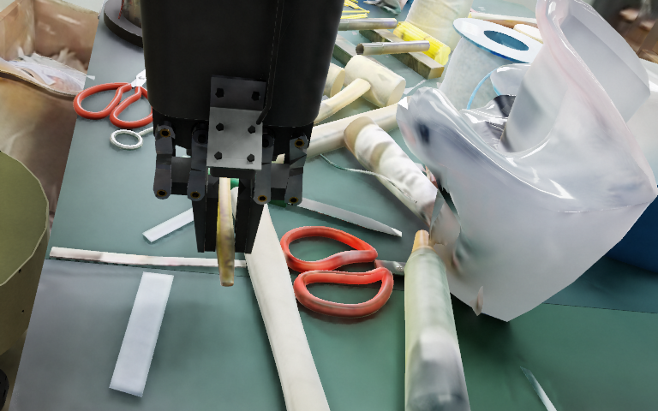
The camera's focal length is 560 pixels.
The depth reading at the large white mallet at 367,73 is 31.8 in.
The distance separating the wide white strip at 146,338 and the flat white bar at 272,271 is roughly 4.3 in.
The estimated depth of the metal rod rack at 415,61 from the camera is 38.9 in.
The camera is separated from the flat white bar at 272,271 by 17.9 in.
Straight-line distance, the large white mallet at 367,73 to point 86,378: 22.9 in.
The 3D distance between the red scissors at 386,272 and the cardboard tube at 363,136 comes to 8.1 in.
